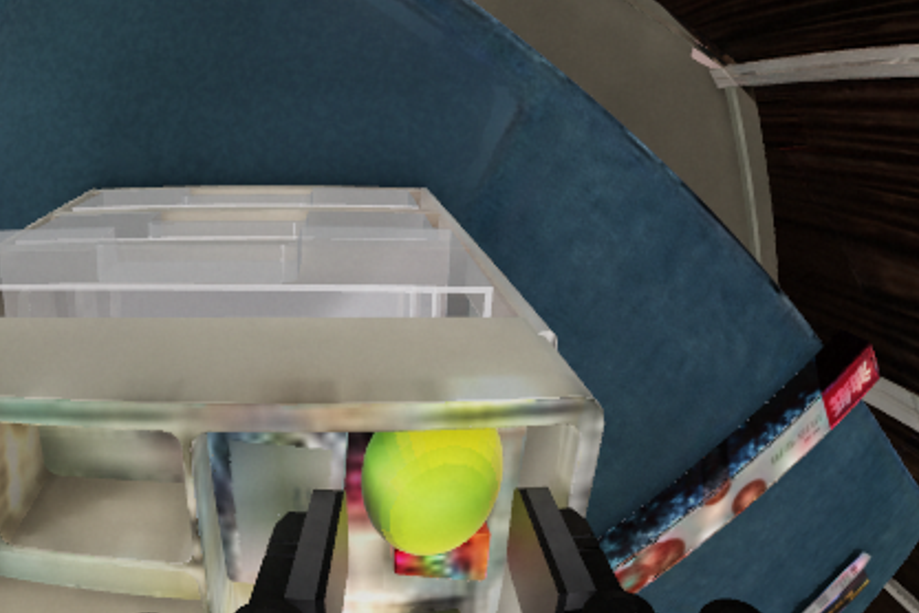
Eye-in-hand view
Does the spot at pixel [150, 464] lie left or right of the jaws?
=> left
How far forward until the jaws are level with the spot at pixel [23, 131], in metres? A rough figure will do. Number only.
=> 0.23
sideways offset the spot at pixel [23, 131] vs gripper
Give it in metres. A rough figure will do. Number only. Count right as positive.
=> -0.25
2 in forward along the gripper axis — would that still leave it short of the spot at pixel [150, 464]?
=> No
